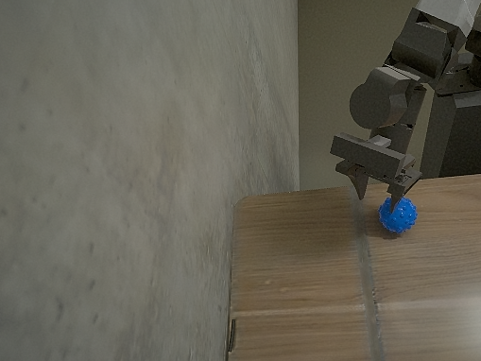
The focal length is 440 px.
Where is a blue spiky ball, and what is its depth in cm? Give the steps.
Position in the image: (399, 222)
Edges: (379, 216), (417, 214)
Apparent size = √((417 − 379)² + (216 − 214)²) = 38 px
True size ≈ 6.2 cm
Distance = focal length × true size / apparent size = 440 × 6.2 / 38 = 71.8 cm
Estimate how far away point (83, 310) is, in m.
0.355
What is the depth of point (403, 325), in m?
0.670
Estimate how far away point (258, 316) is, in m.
0.710
